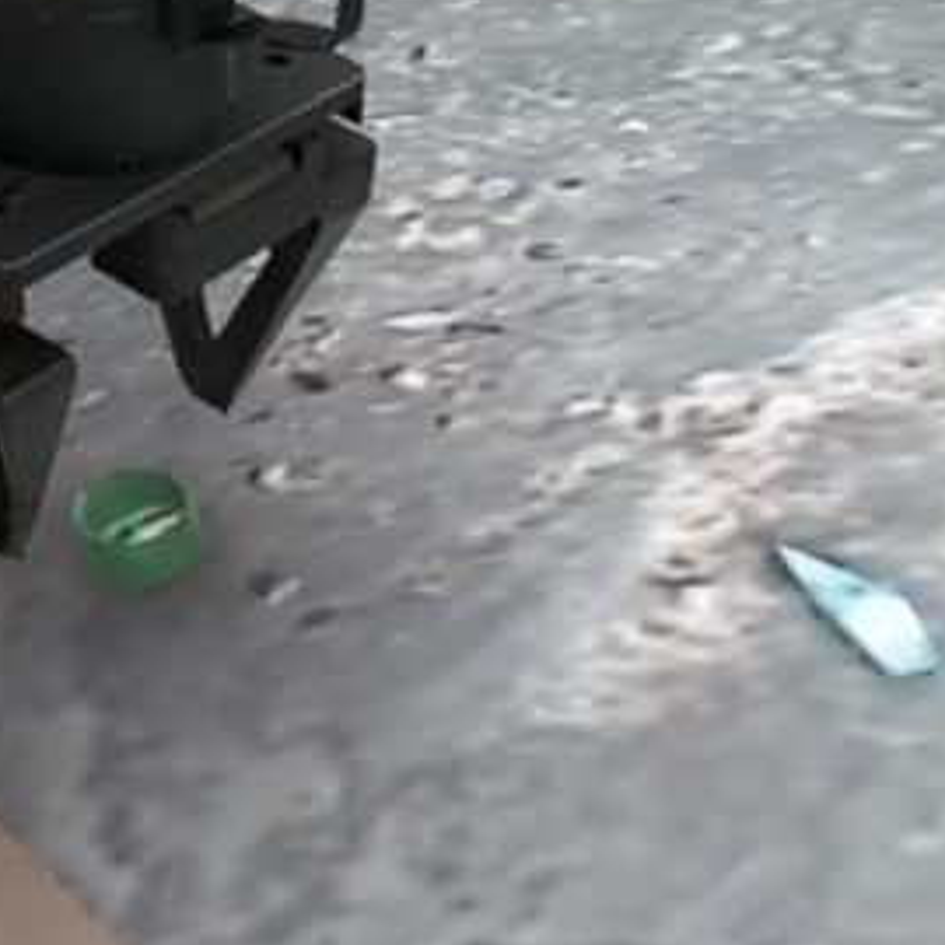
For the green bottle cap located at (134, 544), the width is 27 millimetres.
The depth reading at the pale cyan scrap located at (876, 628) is 393 millimetres.
